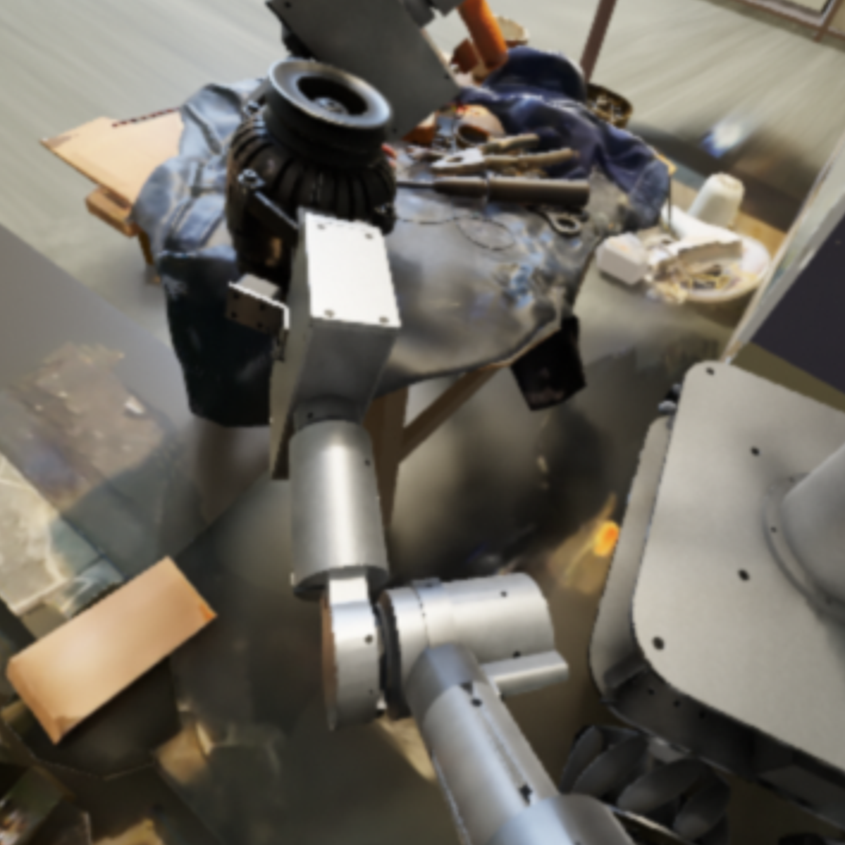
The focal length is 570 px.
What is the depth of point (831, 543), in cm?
60.1
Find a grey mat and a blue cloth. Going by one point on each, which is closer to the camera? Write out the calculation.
Grey mat: at (108, 402), depth ≈ 91.9 cm
Blue cloth: at (535, 77), depth ≈ 80.5 cm
Compare the depths: 80.5 < 91.9
Answer: blue cloth
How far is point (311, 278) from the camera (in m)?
0.285
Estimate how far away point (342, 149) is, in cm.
41.9
